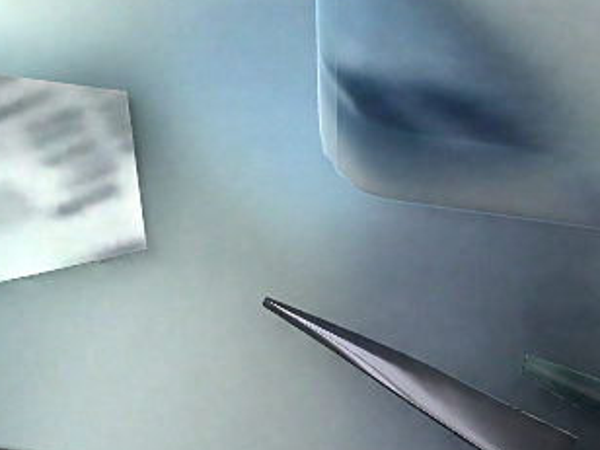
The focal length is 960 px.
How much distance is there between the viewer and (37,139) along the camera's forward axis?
6.84 inches

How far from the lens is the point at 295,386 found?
15.5 cm

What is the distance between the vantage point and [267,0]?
189 millimetres

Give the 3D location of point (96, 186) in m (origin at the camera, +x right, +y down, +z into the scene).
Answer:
(-0.036, -0.007, 0.169)

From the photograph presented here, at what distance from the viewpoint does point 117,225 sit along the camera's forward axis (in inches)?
6.52

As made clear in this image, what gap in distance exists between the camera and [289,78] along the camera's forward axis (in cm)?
18.1

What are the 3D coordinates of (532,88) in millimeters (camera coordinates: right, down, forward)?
(32, -18, 130)

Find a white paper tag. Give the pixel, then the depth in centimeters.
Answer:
[61,162], 17.1 centimeters

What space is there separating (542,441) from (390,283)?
36 millimetres

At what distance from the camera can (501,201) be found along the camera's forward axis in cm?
15.9

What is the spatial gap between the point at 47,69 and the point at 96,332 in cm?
5.5

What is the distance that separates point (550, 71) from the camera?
0.413ft

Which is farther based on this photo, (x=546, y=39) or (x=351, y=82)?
(x=351, y=82)

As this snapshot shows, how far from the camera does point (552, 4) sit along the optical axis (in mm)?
114

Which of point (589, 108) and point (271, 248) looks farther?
point (271, 248)

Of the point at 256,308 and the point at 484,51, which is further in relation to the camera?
the point at 256,308
